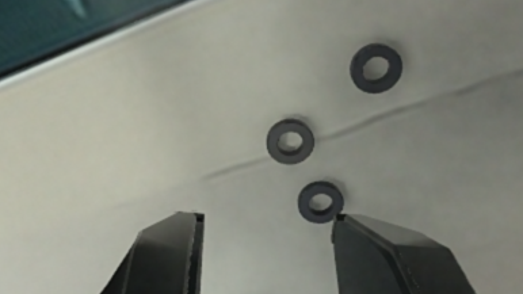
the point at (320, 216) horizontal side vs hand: Right
